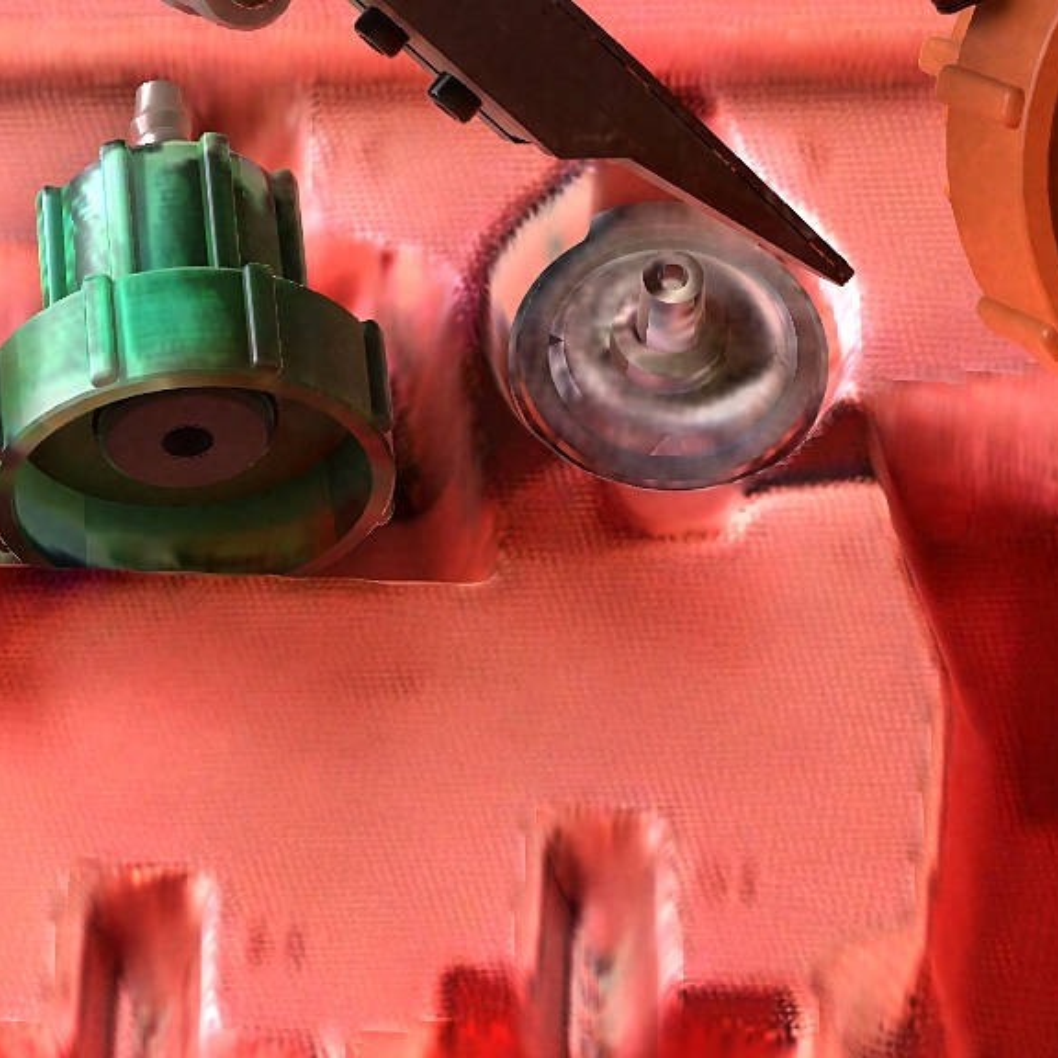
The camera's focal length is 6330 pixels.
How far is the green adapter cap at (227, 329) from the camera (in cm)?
81.5
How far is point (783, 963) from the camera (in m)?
0.790
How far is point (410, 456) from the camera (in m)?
0.850
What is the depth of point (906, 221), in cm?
84.4
